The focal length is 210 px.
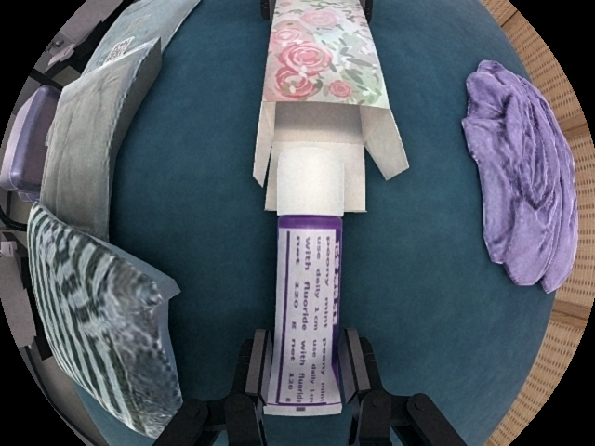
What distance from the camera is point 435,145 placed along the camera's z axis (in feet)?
0.408

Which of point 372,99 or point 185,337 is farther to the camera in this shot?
point 185,337

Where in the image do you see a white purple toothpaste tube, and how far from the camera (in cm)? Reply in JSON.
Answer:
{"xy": [315, 293], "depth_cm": 8.7}

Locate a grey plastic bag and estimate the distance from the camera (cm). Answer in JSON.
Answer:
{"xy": [74, 155], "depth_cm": 10.1}

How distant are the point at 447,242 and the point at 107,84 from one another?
29.4 centimetres

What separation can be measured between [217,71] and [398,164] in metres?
0.148

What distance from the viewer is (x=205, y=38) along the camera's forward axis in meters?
0.129

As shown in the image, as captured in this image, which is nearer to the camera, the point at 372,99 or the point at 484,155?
the point at 372,99

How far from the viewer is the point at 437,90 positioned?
0.414ft

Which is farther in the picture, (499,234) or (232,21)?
(232,21)

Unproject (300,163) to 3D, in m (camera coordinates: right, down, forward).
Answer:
(0.001, -0.024, 0.085)

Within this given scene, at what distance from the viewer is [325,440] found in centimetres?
11.6

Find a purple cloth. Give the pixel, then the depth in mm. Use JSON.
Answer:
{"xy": [512, 183], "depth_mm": 98}

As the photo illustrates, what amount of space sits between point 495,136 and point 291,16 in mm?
165

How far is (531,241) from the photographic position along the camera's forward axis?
0.092 metres

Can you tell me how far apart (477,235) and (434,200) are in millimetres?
52

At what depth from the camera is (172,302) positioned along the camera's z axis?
4.76 inches

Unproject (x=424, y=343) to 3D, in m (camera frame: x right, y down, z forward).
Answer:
(0.094, 0.089, 0.119)

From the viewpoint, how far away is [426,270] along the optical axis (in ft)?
0.398

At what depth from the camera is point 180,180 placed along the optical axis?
124mm
